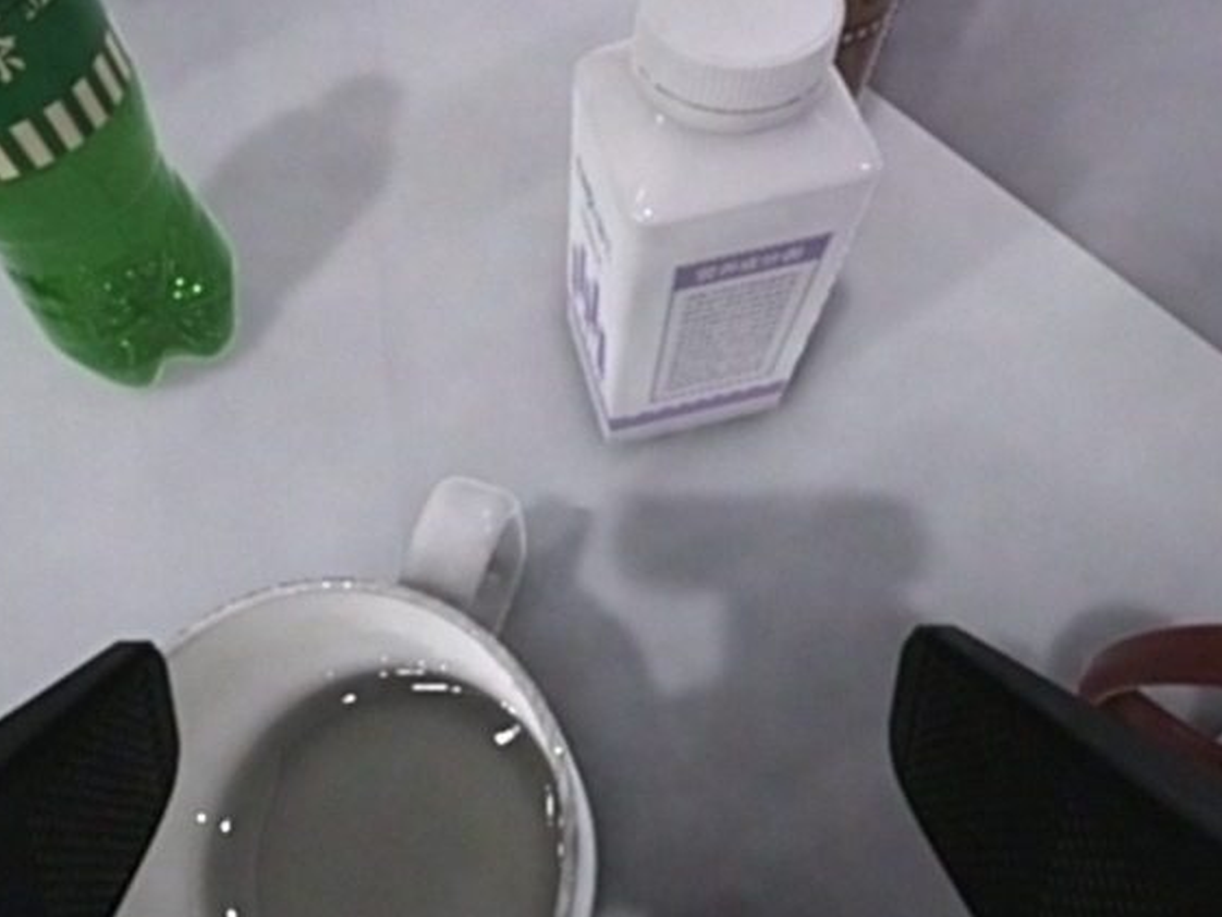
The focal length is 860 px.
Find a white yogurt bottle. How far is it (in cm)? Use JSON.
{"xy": [706, 162], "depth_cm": 17.2}
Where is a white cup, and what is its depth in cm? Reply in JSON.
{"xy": [340, 785], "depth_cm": 19.6}
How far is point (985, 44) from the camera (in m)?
0.284
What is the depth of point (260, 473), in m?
0.262
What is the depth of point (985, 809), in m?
0.098
